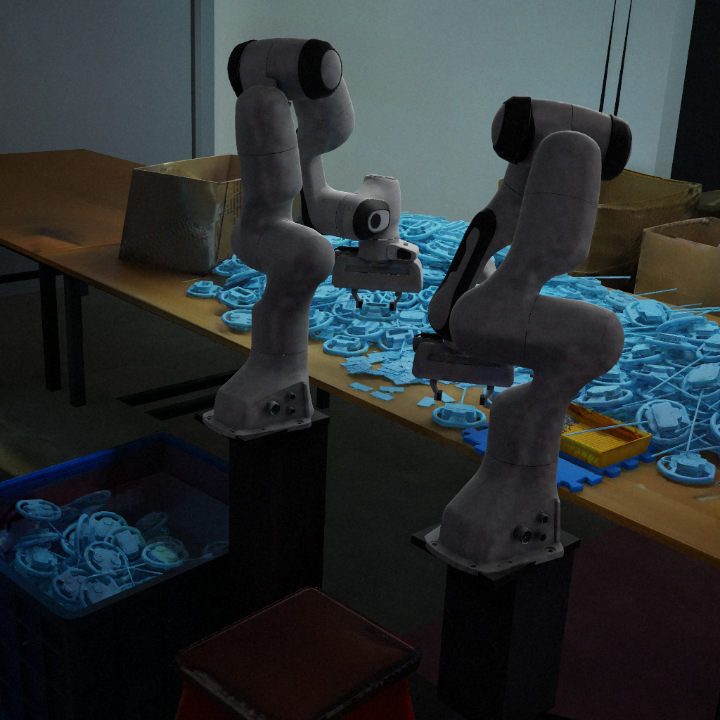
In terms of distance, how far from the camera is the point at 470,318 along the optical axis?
1.506 m

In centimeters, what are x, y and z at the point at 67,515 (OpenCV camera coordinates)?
(-72.3, 38.4, 255.5)

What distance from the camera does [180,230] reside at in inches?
118.68

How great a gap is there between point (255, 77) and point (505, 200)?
0.502m

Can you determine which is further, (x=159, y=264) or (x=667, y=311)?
(x=159, y=264)

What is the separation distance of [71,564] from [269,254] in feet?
3.218

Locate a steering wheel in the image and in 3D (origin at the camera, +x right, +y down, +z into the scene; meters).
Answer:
(699,468), at (0.611, 0.196, 1.861)

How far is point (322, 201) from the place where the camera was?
2.165 m

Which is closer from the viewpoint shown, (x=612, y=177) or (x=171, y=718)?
(x=612, y=177)

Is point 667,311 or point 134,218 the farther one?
point 134,218

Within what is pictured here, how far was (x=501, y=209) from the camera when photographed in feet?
5.735

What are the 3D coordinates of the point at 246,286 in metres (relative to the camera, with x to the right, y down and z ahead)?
(-0.307, -0.199, 2.790)

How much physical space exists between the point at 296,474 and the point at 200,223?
45.65 inches

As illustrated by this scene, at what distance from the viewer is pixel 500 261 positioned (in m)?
2.895

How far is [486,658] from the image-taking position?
1.628m

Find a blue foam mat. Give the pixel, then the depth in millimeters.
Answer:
(571, 476), 1827 millimeters

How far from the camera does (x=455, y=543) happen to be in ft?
5.054

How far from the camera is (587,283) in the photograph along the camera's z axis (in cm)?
287.8

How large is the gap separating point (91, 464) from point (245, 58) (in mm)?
1219
